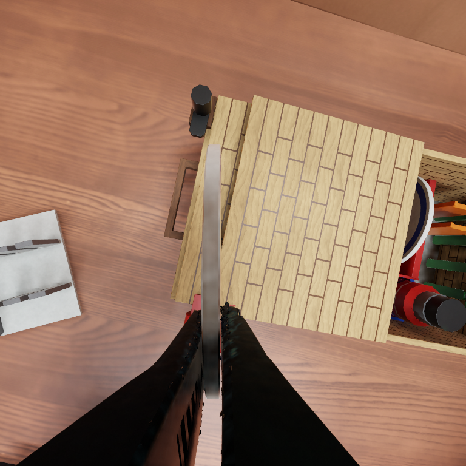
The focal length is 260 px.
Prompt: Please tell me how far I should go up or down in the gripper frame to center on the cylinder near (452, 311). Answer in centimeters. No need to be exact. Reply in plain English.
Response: It's 11cm down.

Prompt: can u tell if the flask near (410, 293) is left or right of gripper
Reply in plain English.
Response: Confirmed: right.

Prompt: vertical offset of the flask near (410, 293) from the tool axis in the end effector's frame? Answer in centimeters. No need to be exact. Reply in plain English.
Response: The gripper should go 11cm down.

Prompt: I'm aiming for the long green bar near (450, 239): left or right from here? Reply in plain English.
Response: I'm going with right.

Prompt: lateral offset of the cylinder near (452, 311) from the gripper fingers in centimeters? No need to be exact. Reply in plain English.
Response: Best guess: 23cm to the right.

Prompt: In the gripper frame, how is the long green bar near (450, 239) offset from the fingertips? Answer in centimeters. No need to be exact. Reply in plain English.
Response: The gripper should go 31cm to the right, 9cm down and 22cm forward.

